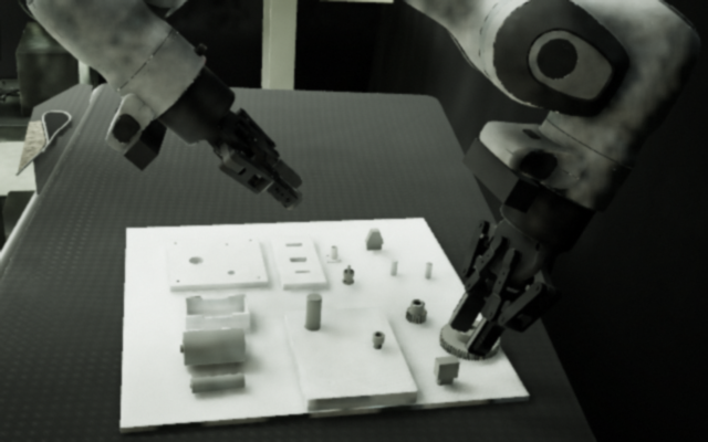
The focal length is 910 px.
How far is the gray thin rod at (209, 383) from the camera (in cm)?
84.4
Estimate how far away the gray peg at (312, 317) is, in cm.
95.9
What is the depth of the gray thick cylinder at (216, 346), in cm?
88.2
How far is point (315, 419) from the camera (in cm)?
84.2
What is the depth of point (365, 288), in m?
1.04
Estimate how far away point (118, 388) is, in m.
0.86
